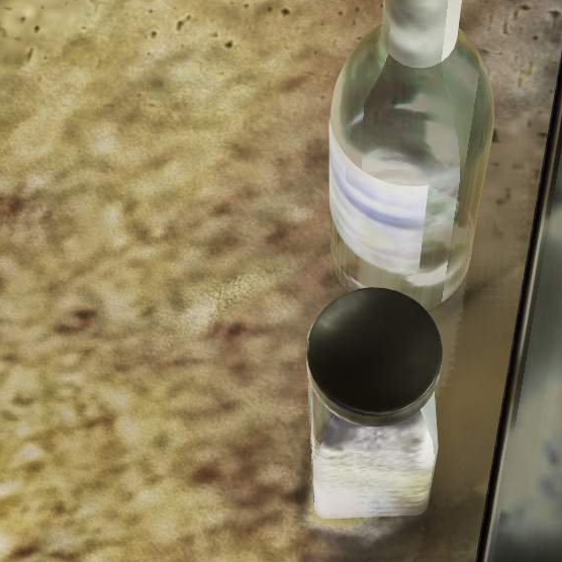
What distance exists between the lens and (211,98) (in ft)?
3.49

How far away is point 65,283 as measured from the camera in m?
1.03

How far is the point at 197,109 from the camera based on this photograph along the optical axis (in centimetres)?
106.1

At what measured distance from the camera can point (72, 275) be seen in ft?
3.39

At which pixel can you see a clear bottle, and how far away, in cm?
[417,249], 93.2 cm

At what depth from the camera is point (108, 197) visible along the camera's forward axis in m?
1.05

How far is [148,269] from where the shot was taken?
1.03 metres

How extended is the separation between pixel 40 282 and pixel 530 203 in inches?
9.62

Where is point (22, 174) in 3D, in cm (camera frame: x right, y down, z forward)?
(-13.0, -5.4, 105.1)

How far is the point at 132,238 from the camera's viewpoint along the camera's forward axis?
103.8 cm

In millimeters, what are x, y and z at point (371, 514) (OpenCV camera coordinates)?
(42, 109, 982)

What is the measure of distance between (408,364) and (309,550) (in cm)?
17.0

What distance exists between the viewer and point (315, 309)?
102.3cm
